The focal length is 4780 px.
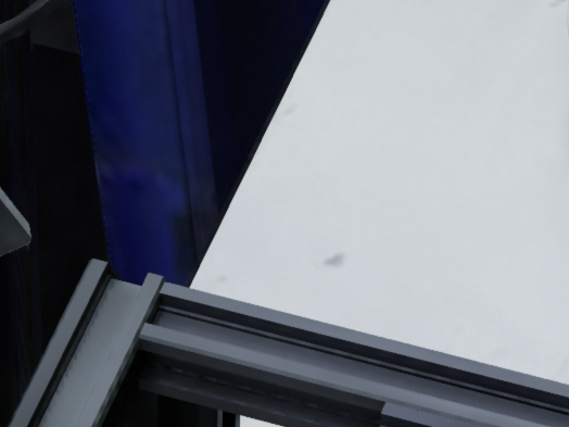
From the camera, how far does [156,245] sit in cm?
256.3

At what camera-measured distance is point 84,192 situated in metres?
3.088

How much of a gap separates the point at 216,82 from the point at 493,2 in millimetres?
560

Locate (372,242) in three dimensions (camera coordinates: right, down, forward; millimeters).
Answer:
(34, 11, 1857)

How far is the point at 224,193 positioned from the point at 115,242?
0.071 meters

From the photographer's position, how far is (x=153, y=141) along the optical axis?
2504mm

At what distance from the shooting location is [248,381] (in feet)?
3.845

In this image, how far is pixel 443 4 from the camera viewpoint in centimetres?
195.1

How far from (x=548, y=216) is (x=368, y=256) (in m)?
0.074

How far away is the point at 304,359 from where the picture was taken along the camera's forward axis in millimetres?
1168

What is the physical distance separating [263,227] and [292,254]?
18 mm

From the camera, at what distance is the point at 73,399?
1.157 meters

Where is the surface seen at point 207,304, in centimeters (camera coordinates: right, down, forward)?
(-1.9, 2.2, 117.2)

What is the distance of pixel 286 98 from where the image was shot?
191.1 cm

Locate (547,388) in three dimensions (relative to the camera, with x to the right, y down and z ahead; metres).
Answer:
(0.063, 0.042, 1.155)

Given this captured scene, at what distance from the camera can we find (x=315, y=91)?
1914 millimetres
